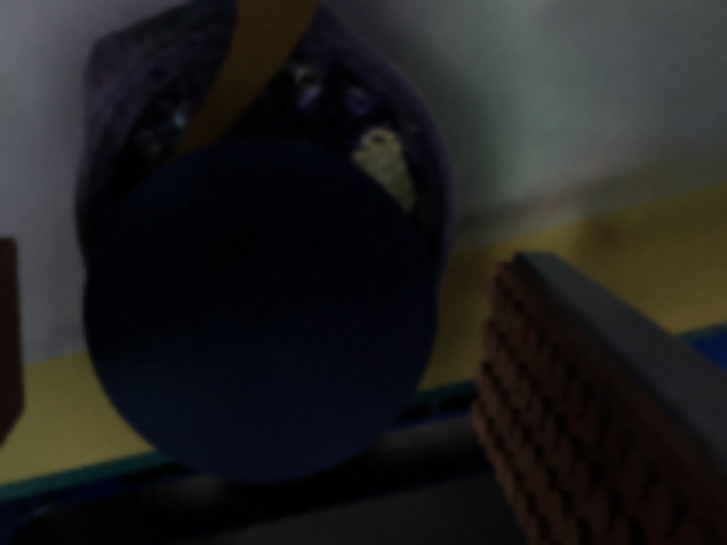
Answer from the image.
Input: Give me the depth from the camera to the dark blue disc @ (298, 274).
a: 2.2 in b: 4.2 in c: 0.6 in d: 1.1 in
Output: b
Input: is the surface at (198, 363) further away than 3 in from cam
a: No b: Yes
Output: b
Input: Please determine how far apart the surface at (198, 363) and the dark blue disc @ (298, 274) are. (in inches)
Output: 0.6 in
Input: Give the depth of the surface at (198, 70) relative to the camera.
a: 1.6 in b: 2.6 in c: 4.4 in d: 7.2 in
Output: c
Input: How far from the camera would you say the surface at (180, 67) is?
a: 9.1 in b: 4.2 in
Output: b
